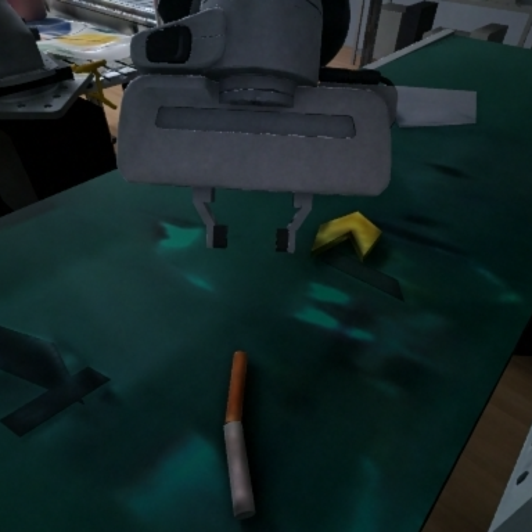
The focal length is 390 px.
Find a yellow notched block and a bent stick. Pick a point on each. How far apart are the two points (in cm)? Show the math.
Yellow notched block: pixel (365, 233), depth ≈ 46.3 cm
Bent stick: pixel (245, 493), depth ≈ 25.8 cm
Offset across the image ≈ 22.8 cm
Depth offset = 46.3 - 25.8 = 20.5 cm
Total distance = sqrt(offset across the image^2 + depth offset^2) = sqrt(22.8^2 + 20.5^2) = 30.7 cm
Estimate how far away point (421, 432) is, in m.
0.303
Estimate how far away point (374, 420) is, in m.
0.310
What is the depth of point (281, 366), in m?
0.344
